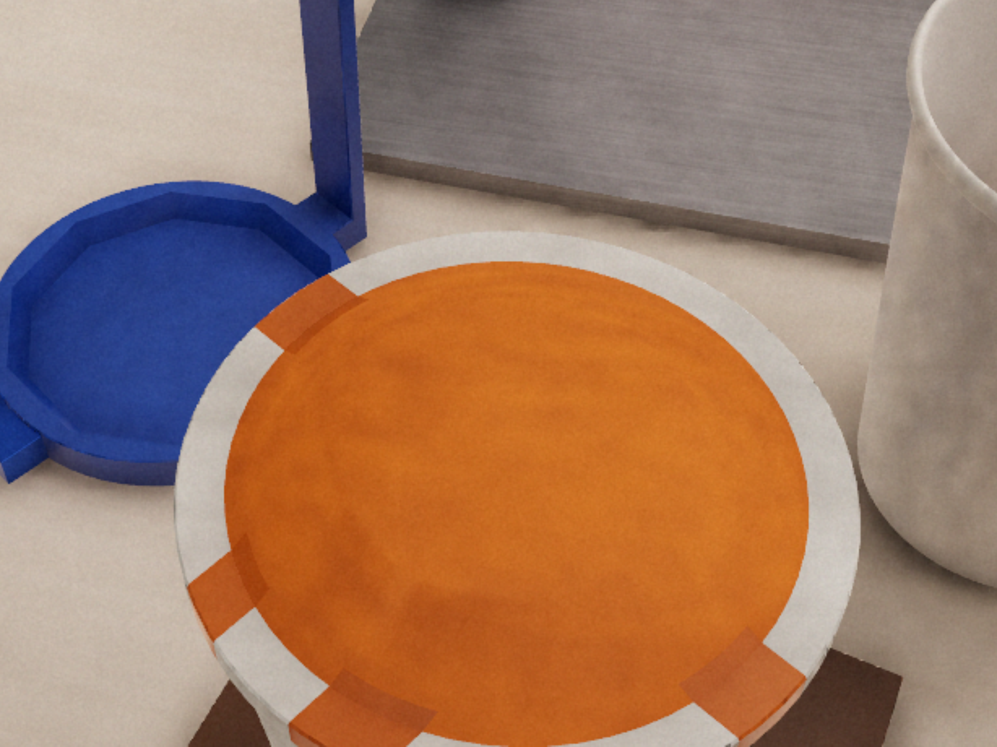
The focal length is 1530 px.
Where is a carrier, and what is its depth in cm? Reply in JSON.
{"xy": [99, 281], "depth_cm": 31.5}
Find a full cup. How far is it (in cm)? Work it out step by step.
Position in the image: (702, 531)
Edges: (174, 488), (856, 488)
Size in pixels = 856 − 174 = 682 px
Physical size ≈ 7.5 cm
Depth = focal length × physical size ÷ size in pixels = 1530 × 7.5 ÷ 682 = 16.8 cm
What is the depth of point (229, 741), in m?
0.244
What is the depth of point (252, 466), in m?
0.167
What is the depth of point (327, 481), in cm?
16.1
